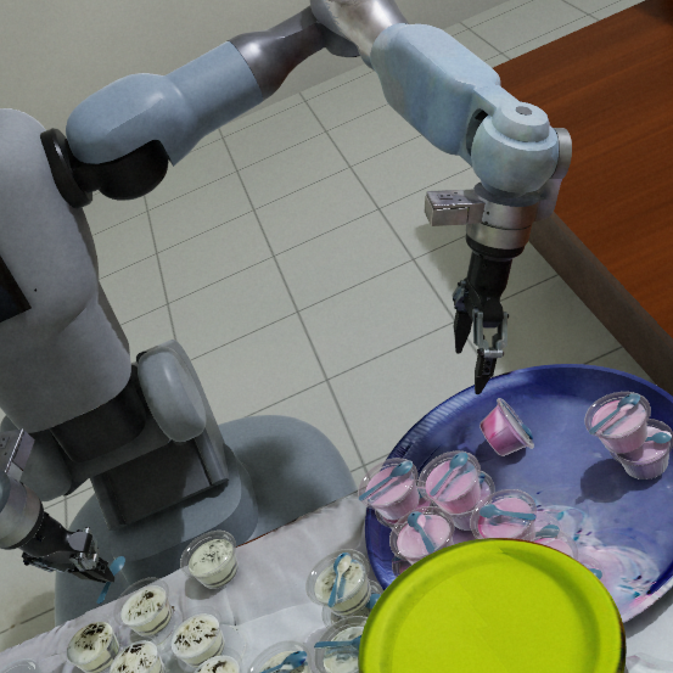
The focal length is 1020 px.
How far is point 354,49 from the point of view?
1.350m

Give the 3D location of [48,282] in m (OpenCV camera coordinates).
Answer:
(-0.354, -0.066, 1.270)

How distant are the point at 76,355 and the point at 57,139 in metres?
0.275

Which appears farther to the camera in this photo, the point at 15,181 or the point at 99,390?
the point at 99,390

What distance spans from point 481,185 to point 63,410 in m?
0.629

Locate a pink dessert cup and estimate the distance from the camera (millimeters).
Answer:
[510, 435], 1333 millimeters

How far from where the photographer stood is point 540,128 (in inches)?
43.07

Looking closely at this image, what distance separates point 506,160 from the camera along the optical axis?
1.097 metres

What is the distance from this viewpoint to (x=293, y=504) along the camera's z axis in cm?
172.1

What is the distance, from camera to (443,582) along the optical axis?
1.014 m

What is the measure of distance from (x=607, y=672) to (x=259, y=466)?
1011mm

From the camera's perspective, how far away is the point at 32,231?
4.087 ft

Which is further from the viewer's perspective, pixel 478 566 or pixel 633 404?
pixel 633 404

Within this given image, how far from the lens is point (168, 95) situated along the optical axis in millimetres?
1266

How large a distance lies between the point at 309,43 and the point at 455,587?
2.412ft

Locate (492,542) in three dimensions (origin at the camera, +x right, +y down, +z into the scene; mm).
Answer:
(158, 208, 1028)

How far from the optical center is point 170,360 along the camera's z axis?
1.473 metres

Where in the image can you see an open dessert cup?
[132,655]

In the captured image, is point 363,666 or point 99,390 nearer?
point 363,666
